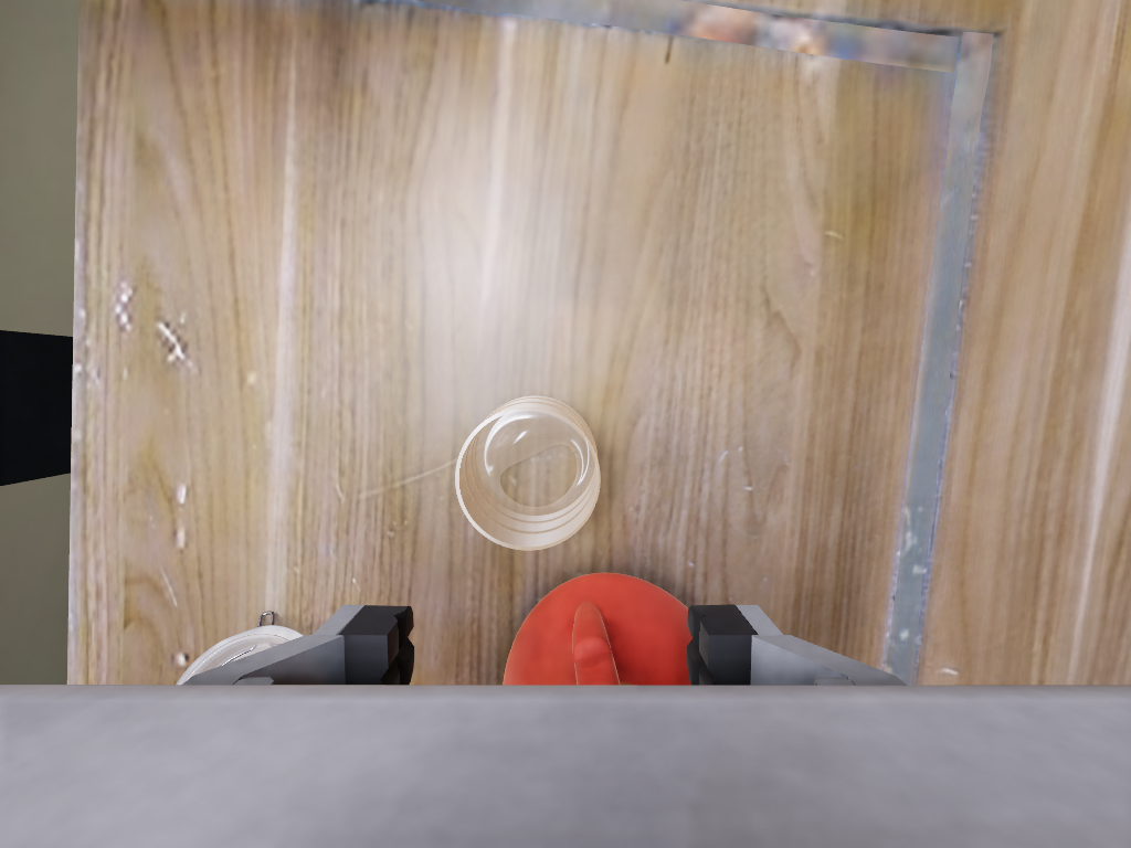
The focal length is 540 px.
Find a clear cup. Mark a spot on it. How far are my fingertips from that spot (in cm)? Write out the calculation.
Where the fingertips would meet: at (550, 634), depth ≈ 12.2 cm
Clear cup: at (517, 527), depth ≈ 26.0 cm
Forward = object depth − fingertip depth = 26.0 − 12.2 = 13.8 cm
Right of the fingertips ≈ -2.0 cm
Down from the fingertips ≈ 0.2 cm
Total distance = √(forward² + right² + down²) = √(13.8² + (-2.0)² + 0.2²) = 13.9 cm
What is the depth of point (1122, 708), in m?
0.063
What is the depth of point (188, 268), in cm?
28.5
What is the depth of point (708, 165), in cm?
28.3
